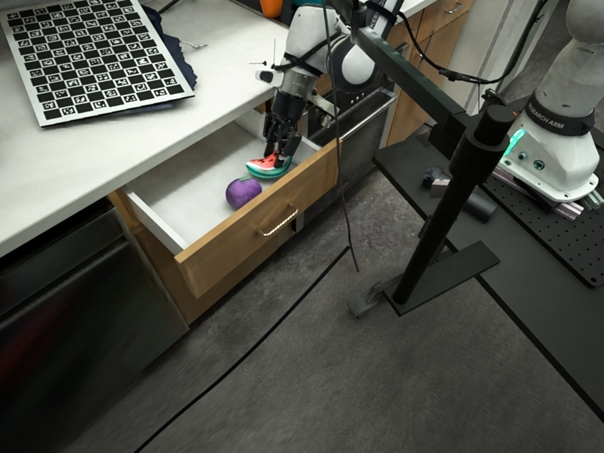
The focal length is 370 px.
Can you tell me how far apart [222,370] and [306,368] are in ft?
1.022

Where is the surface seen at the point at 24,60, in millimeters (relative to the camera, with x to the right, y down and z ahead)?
(-644, -387, 851)

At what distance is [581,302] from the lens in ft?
2.233

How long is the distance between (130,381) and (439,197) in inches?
50.84

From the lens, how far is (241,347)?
140.1 cm

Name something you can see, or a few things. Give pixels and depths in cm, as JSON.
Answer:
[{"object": "dark cylinder", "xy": [484, 213], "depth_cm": 76.5}, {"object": "calibration board", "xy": [140, 74], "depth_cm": 83.7}]

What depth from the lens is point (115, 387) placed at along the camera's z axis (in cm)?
116.3

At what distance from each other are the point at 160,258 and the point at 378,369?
0.888 meters

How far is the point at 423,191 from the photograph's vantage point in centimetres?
83.2

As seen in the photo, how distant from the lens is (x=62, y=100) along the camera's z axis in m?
0.806

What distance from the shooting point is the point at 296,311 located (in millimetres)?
1493

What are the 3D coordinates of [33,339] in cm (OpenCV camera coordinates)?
(-58.2, 24.6, 79.3)

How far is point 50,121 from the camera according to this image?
2.568 ft

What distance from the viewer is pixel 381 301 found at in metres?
1.443

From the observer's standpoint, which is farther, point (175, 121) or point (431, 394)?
point (431, 394)

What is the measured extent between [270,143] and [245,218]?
0.266 meters

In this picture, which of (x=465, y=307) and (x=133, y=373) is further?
(x=465, y=307)

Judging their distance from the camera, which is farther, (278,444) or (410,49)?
(410,49)
